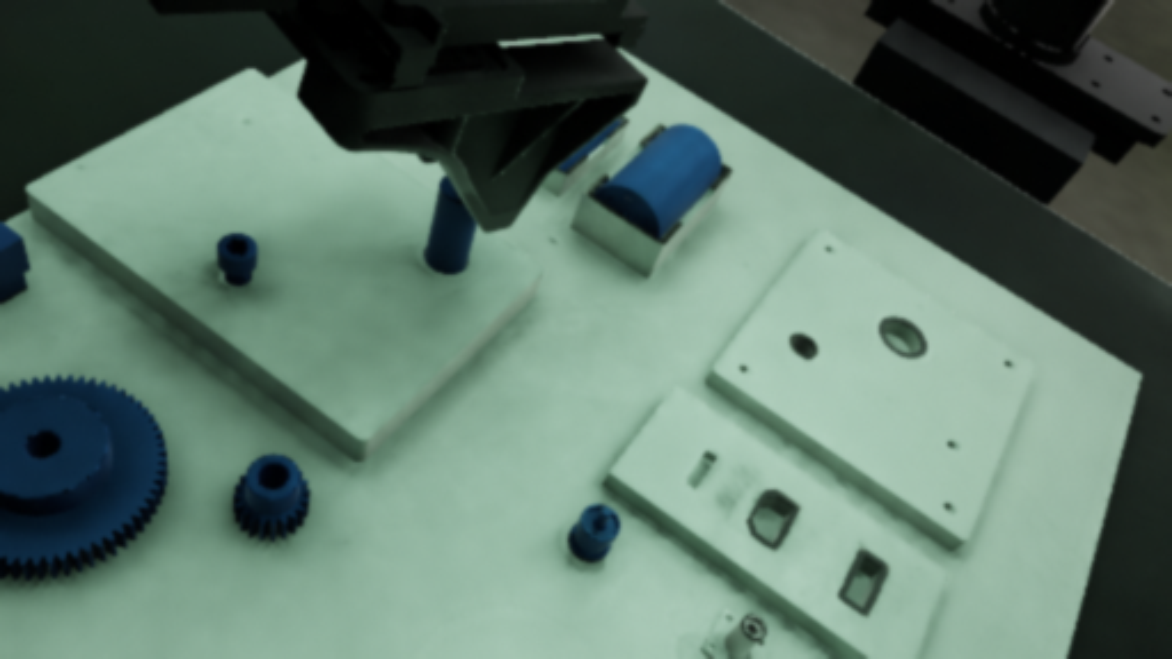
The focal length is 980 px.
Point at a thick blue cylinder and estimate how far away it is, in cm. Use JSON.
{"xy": [671, 165], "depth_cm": 40.4}
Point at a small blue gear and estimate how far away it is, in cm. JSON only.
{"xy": [280, 509], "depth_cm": 28.7}
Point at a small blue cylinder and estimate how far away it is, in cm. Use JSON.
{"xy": [236, 264], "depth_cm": 32.1}
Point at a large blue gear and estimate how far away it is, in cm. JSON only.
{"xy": [115, 479], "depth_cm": 28.3}
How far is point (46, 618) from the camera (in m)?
0.27
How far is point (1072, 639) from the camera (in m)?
0.36
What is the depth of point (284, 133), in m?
0.38
